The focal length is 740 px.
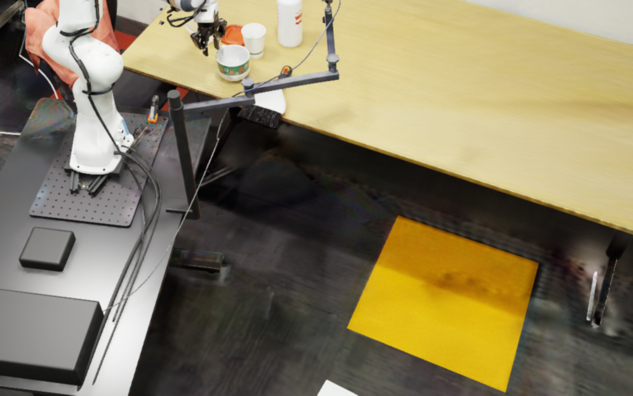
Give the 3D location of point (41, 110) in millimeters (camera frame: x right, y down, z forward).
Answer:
(-916, -292, 2472)

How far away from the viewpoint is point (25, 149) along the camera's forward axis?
7.736 ft

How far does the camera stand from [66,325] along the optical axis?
6.121 feet

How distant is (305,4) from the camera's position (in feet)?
9.735

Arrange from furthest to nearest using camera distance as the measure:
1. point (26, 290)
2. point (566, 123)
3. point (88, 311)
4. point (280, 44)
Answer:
1. point (280, 44)
2. point (566, 123)
3. point (26, 290)
4. point (88, 311)

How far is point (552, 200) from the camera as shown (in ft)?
7.684

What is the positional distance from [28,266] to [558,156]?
1.685m

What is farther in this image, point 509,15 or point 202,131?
point 509,15

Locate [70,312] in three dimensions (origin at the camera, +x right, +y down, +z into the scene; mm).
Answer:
(-627, 292, 1888)

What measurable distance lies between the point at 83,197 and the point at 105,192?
6.6cm

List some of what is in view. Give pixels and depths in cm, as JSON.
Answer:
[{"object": "mug", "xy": [228, 65], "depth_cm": 258.9}, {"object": "white water bottle", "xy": [293, 25], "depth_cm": 271.7}, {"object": "white cup", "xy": [255, 48], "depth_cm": 270.4}]

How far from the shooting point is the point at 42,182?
2.273 m

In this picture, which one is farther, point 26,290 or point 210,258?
point 210,258

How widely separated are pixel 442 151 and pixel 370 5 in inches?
32.20

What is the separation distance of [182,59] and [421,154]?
37.91 inches

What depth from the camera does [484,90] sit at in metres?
2.661

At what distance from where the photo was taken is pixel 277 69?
271.5 cm

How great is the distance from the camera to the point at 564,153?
247.3 cm
